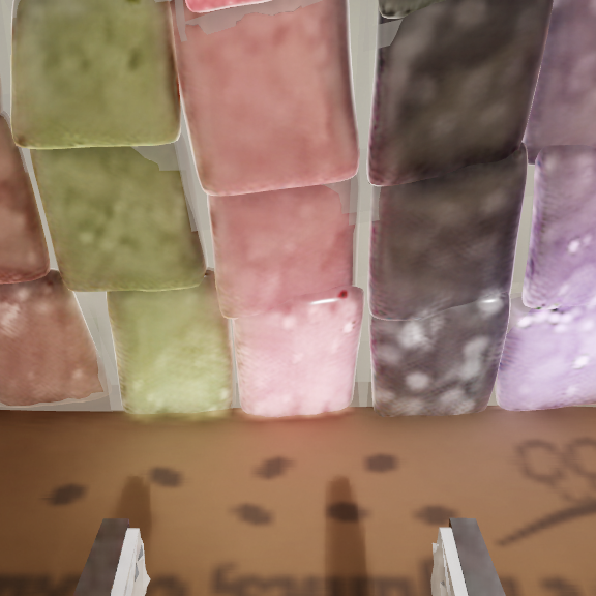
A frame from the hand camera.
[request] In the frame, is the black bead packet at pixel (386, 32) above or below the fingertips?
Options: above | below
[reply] above
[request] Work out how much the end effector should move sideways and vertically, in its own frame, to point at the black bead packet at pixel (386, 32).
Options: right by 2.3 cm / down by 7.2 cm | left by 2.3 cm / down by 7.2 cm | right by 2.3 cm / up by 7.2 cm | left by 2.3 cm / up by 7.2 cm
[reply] right by 2.3 cm / up by 7.2 cm
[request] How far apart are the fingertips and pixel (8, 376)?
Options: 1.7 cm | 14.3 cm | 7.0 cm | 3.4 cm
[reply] 14.3 cm
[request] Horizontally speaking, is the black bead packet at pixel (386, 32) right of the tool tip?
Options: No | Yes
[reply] Yes
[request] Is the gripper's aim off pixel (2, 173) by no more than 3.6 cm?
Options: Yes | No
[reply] No
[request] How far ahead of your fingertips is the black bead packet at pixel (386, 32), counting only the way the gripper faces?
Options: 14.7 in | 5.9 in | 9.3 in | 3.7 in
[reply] 3.7 in
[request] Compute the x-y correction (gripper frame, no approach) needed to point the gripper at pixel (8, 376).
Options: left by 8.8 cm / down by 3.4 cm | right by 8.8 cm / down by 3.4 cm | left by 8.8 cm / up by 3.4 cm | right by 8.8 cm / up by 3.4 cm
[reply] left by 8.8 cm / down by 3.4 cm
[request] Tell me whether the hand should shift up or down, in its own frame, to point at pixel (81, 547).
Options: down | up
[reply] down
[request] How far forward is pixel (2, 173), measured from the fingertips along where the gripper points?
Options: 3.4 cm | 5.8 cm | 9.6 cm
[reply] 9.6 cm
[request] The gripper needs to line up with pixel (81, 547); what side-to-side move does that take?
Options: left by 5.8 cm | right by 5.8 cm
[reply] left by 5.8 cm
